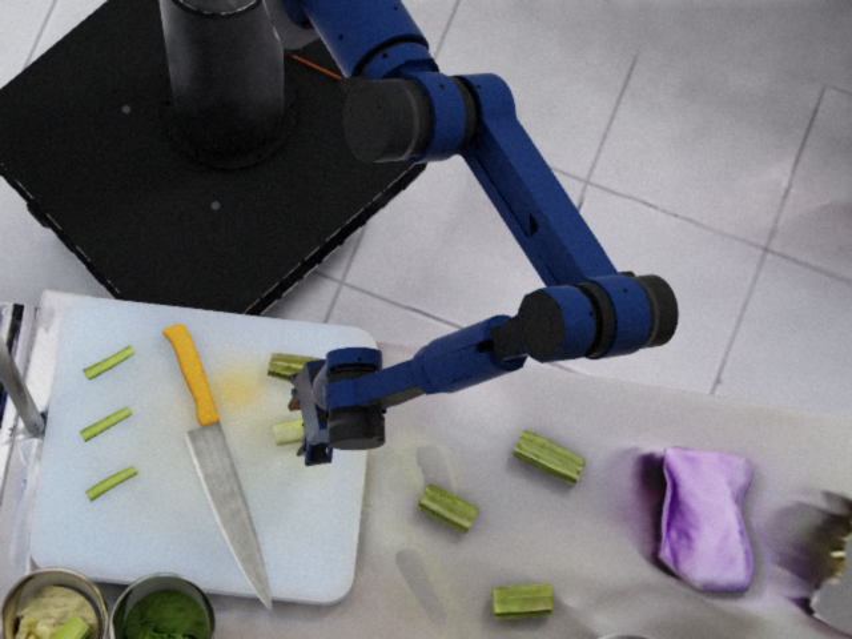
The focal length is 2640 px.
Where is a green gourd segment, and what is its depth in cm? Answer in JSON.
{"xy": [510, 606], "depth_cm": 319.9}
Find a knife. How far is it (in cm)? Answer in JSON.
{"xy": [205, 437], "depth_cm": 321.9}
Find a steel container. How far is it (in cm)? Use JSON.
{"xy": [63, 579], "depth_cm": 317.1}
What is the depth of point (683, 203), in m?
4.248
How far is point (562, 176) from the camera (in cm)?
424.9
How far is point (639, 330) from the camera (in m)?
2.633
